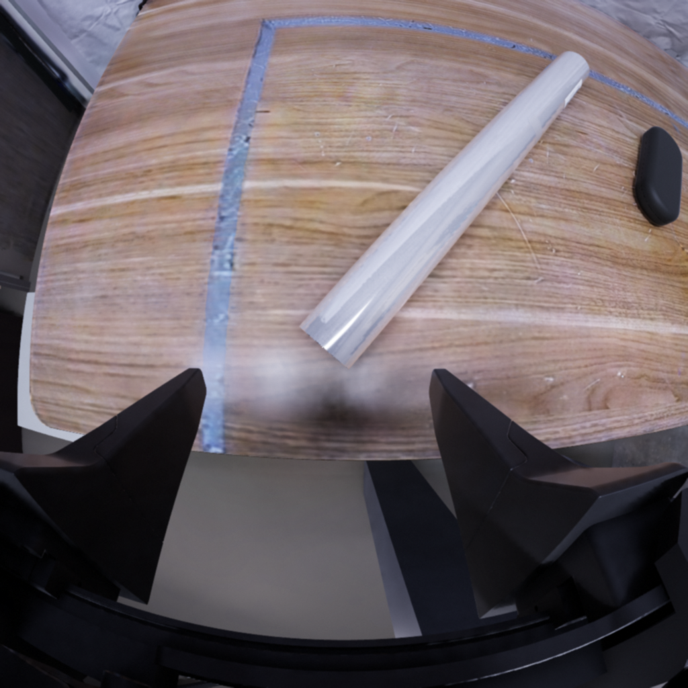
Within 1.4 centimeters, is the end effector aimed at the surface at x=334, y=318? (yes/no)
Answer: no
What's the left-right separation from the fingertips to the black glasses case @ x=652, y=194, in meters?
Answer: 0.342 meters to the right
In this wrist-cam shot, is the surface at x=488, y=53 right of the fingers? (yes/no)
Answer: yes
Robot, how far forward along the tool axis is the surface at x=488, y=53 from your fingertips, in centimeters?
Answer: approximately 32.2 centimeters
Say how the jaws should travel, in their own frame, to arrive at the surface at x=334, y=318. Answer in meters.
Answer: 0.004 meters to the right; 0.027 meters down; 0.101 meters forward
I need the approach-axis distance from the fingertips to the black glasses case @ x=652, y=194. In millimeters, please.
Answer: approximately 201 millimeters
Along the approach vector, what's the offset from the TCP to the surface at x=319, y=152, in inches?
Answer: approximately 8.7 inches
